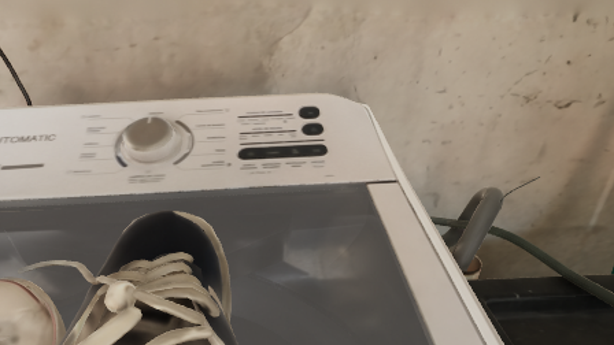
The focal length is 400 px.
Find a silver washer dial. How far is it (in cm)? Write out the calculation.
Location: (159, 141)
Edge pixels: (122, 141), (183, 141)
Size in the image = 183 - 122 = 61 px
Actual size ≈ 6.9 cm
Depth = focal length * actual size / size in the image = 400 * 6.9 / 61 = 45.2 cm
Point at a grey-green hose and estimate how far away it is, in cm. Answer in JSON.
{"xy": [574, 277], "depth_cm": 48.6}
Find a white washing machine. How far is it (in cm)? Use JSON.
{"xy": [77, 132], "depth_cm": 48.8}
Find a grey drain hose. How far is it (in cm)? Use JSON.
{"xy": [465, 243], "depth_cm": 53.1}
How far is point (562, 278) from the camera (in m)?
0.51
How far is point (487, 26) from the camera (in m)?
0.62
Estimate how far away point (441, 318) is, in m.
0.28
